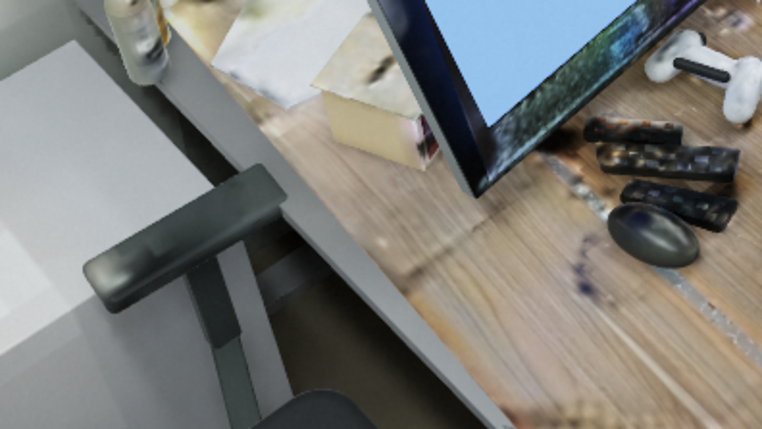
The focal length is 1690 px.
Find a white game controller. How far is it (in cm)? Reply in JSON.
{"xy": [716, 72], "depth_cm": 212.7}
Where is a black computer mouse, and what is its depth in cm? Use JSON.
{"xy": [672, 233], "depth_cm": 197.1}
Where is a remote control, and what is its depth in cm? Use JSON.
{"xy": [616, 131], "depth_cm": 211.1}
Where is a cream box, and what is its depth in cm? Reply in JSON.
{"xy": [405, 143], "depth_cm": 208.9}
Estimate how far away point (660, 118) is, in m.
2.143
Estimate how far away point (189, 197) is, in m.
2.287
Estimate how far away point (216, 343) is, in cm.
221.8
